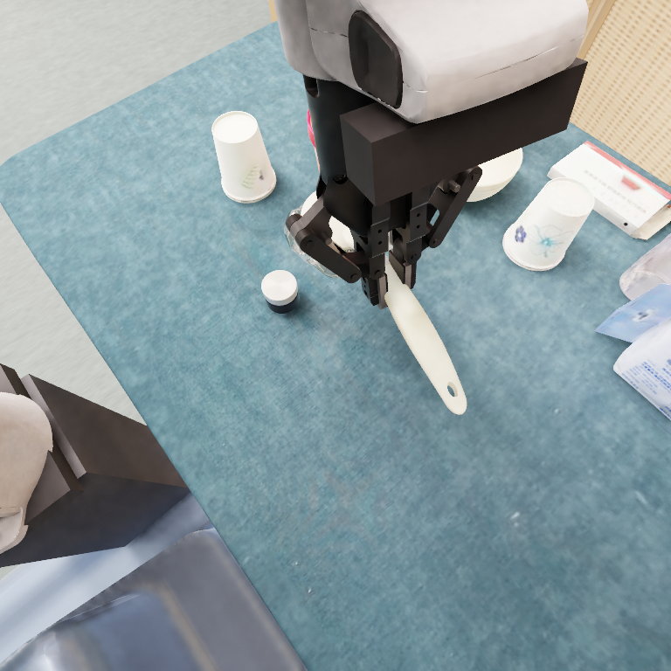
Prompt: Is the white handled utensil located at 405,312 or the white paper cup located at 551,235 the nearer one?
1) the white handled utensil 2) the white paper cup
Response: 1)

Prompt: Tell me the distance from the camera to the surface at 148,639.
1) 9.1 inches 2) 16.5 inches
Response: 2)

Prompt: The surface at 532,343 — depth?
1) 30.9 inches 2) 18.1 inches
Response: 2)

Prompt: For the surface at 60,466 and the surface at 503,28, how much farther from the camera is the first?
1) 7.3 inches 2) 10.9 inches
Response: 2)

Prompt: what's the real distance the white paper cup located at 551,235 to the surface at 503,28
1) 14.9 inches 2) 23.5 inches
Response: 1)

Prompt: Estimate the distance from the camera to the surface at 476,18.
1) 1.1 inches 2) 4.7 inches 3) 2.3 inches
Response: 2)

